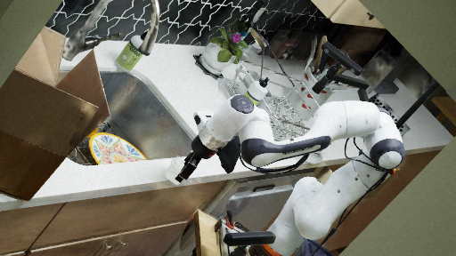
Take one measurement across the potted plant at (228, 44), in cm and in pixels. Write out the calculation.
Real size ≈ 17.2 cm
Endpoints: (211, 68), (238, 31)
Size in the image = √((238 − 211)² + (68 − 31)²) = 46 px
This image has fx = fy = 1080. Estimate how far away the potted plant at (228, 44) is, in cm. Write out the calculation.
Distance = focal length × real size / size in the image = 1080 × 17.2 / 46 = 403.8 cm
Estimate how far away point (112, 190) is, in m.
3.050
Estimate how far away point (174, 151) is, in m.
3.672
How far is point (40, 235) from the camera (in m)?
3.010
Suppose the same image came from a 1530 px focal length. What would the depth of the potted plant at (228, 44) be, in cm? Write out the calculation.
Distance = focal length × real size / size in the image = 1530 × 17.2 / 46 = 572.1 cm
